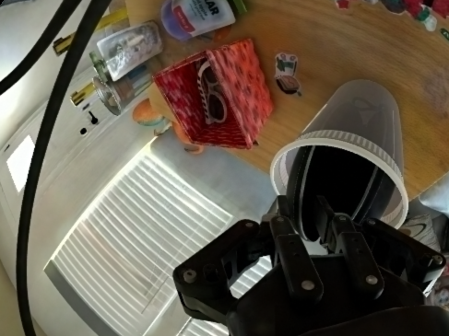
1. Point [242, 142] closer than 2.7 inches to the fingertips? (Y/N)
N.
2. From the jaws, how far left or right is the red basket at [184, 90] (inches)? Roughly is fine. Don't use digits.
Left: six inches.
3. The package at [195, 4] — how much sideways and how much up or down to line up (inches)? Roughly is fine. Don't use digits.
Left: five inches; up: nine inches.
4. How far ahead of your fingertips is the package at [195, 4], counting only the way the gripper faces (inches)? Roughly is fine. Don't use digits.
Four inches.
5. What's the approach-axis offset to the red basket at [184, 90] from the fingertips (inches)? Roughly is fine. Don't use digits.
Seven inches.
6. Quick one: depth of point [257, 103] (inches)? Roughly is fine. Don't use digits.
Ten inches.
